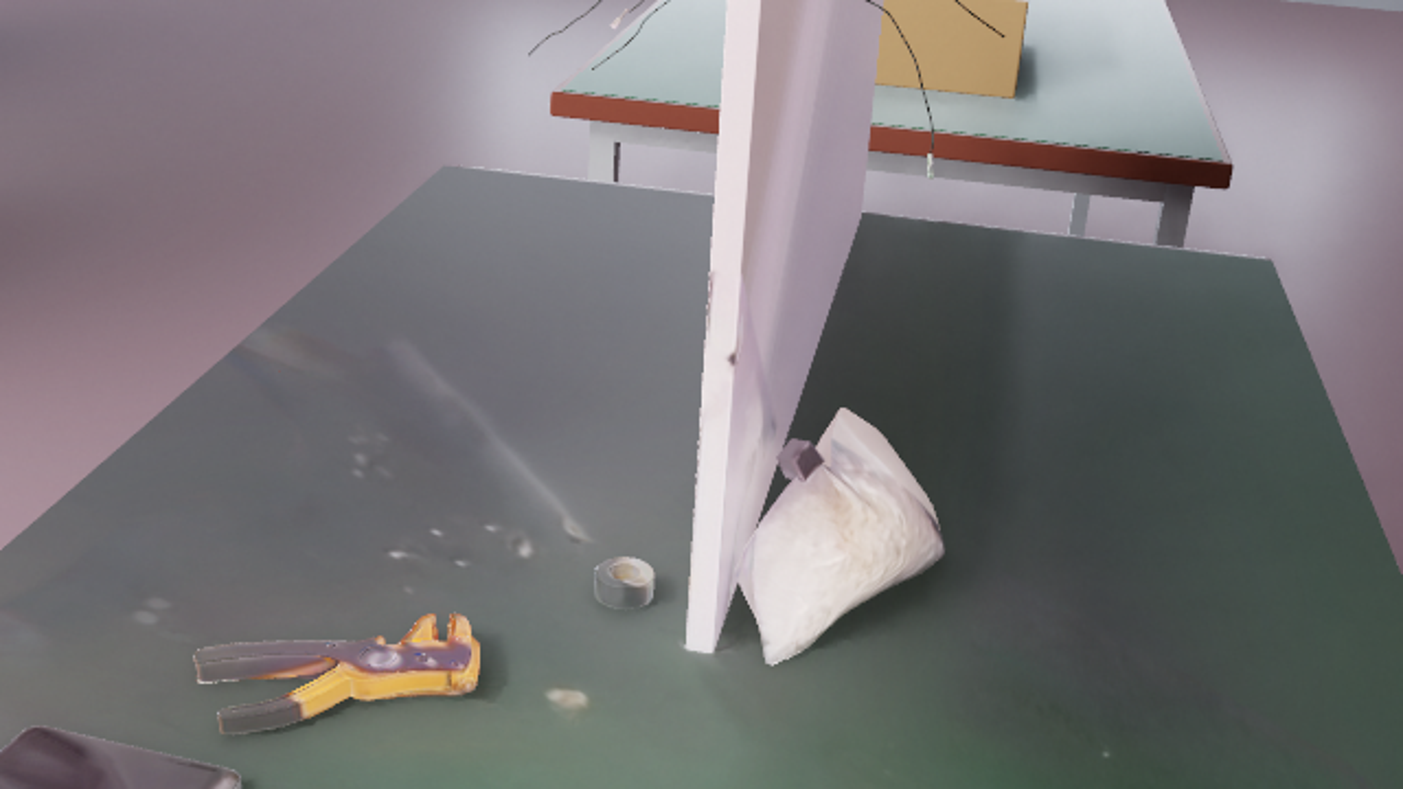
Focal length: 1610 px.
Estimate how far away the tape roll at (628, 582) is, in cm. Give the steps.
True size ≈ 4.0 cm
Opposite edges: (594, 582), (652, 582)
Size in the image = 652 − 594 = 58 px
Distance from the camera = focal length × true size ÷ size in the image = 1610 × 4.0 ÷ 58 = 111.0 cm
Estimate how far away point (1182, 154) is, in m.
2.303
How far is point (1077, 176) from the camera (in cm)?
238.1
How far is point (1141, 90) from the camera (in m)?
2.648
